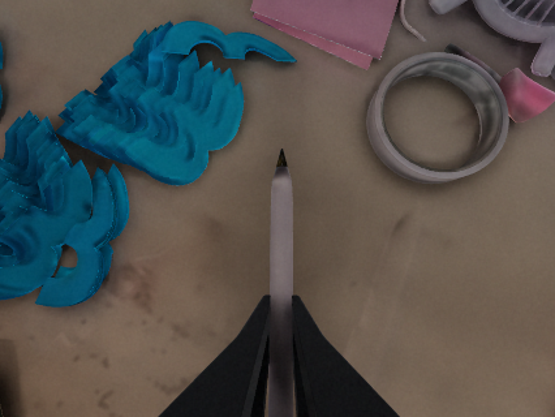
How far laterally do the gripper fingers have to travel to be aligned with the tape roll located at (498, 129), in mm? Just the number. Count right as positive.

149

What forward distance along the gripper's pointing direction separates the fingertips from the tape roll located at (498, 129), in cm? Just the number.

8.4

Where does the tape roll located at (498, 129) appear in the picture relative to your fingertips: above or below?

above

